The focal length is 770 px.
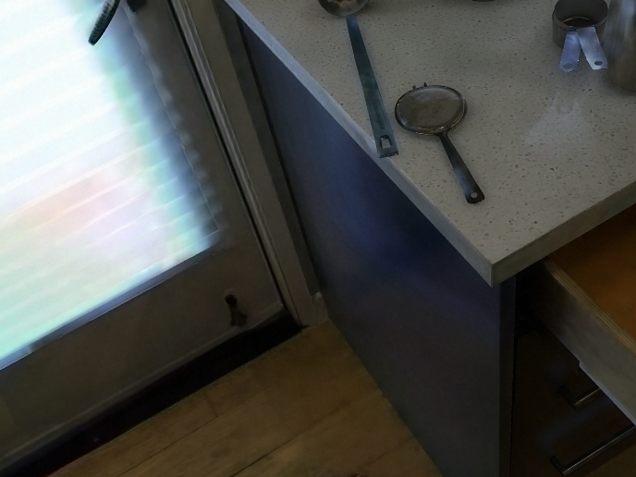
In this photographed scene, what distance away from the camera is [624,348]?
692 millimetres

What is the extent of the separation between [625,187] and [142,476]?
123.8cm

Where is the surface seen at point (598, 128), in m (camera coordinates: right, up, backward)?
(0.274, 0.108, -0.765)

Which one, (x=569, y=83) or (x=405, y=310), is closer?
(x=569, y=83)

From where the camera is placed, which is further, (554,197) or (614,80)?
(614,80)

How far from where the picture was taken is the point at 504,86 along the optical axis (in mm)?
825

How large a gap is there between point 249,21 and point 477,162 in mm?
415

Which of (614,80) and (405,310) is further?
(405,310)

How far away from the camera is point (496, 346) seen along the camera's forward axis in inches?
33.45

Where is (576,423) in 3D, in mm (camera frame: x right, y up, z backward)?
(379, -273, -1147)

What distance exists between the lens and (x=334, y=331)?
1.757 metres

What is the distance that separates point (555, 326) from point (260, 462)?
0.944m

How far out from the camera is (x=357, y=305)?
141.9 cm

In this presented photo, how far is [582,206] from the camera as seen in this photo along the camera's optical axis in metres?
0.709

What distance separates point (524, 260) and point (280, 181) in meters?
0.776

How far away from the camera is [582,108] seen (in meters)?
0.785

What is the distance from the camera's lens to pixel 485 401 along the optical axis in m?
0.993
